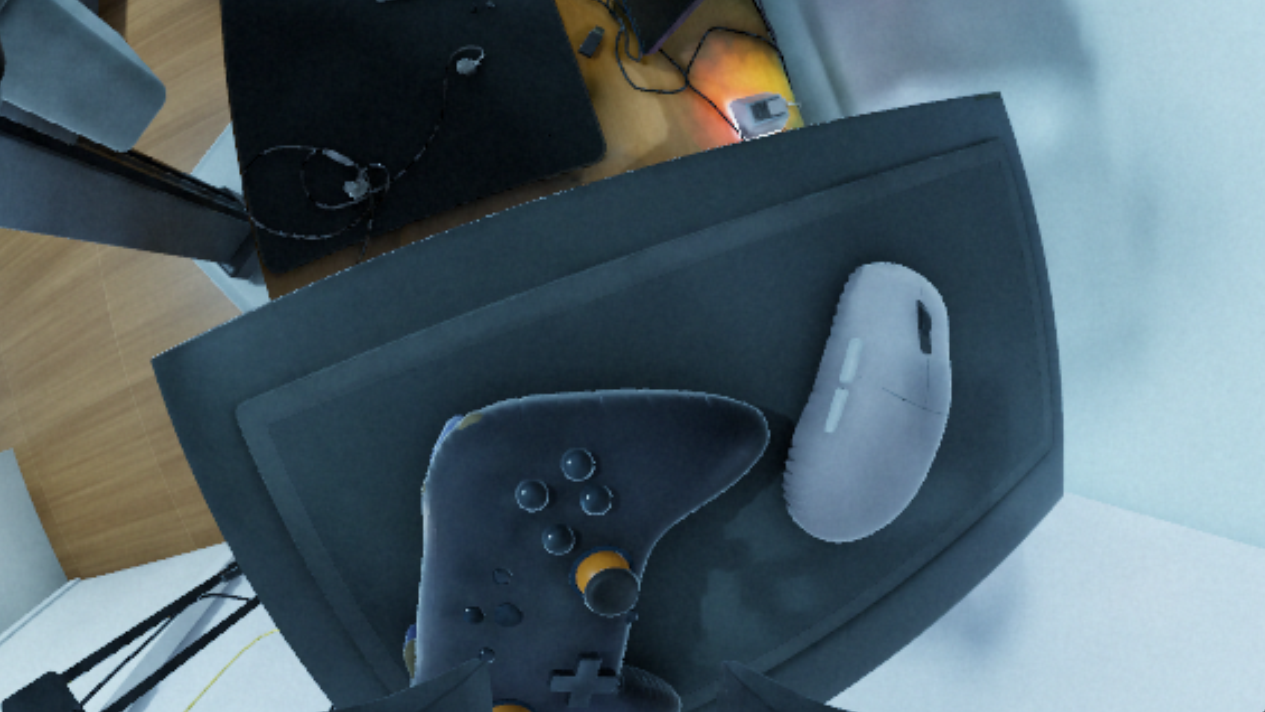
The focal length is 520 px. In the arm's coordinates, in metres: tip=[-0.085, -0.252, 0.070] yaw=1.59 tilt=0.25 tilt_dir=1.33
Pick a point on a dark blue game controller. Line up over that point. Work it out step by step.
Dark blue game controller: at (536, 518)
Where the gripper would land: (563, 577)
Error right in the image ≈ -0.007 m
Error up in the image ≈ 0.018 m
Image right, in the arm's axes = (cos(yaw), sin(yaw)) = (cos(1.59), sin(1.59)) = (-0.019, 1.000)
Image up, in the arm's axes = (-sin(yaw), cos(yaw)) = (-1.000, -0.019)
Move = error right * image right + error up * image up = -0.007 * (-0.019, 1.000) + 0.018 * (-1.000, -0.019) = (-0.018, -0.007) m
New position = tip + move = (-0.085, -0.252) + (-0.018, -0.007) = (-0.103, -0.259) m
Distance to move = sqrt((-0.018)^2 + (-0.007)^2) = 0.019 m
Lined up before moving (within 0.02 m)? 0.019 < 0.02, so yes
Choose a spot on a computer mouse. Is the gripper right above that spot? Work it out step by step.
Computer mouse: at (885, 343)
Where the gripper would land: (563, 577)
Error right in the image ≈ 0.121 m
Error up in the image ≈ 0.061 m
Image right, in the arm's axes = (cos(yaw), sin(yaw)) = (cos(1.59), sin(1.59)) = (-0.019, 1.000)
Image up, in the arm's axes = (-sin(yaw), cos(yaw)) = (-1.000, -0.019)
Move = error right * image right + error up * image up = 0.121 * (-0.019, 1.000) + 0.061 * (-1.000, -0.019) = (-0.063, 0.120) m
New position = tip + move = (-0.085, -0.252) + (-0.063, 0.120) = (-0.148, -0.132) m
Distance to move = sqrt((-0.063)^2 + 0.120^2) = 0.136 m
Lined up (within 0.02 m)? 0.136 >= 0.02, so no
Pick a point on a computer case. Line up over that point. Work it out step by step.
Computer case: at (713, 175)
Where the gripper would land: (563, 577)
Error right in the image ≈ 0.063 m
Error up in the image ≈ 0.123 m
Image right, in the arm's axes = (cos(yaw), sin(yaw)) = (cos(1.59), sin(1.59)) = (-0.019, 1.000)
Image up, in the arm's axes = (-sin(yaw), cos(yaw)) = (-1.000, -0.019)
Move = error right * image right + error up * image up = 0.063 * (-0.019, 1.000) + 0.123 * (-1.000, -0.019) = (-0.124, 0.061) m
New position = tip + move = (-0.085, -0.252) + (-0.124, 0.061) = (-0.209, -0.191) m
Distance to move = sqrt((-0.124)^2 + 0.061^2) = 0.138 m
Lined up before moving (within 0.02 m)? 0.138 >= 0.02, so no
